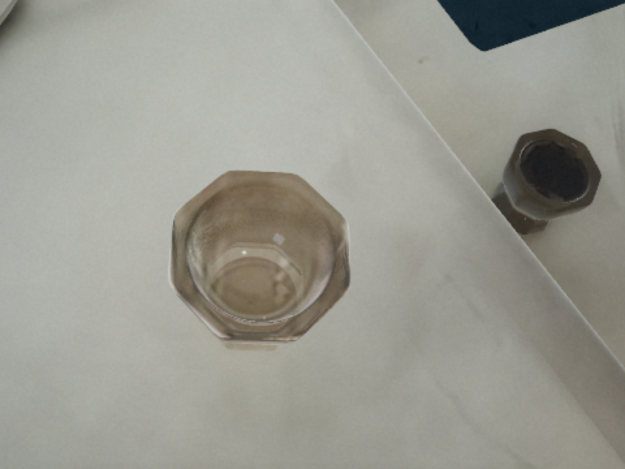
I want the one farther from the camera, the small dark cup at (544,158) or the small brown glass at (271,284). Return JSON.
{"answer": "small dark cup"}
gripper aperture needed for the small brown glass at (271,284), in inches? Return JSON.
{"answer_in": 1.3}
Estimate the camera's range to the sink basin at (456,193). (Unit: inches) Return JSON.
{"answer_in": 7.2}
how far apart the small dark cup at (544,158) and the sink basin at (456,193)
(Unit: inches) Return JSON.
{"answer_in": 4.2}
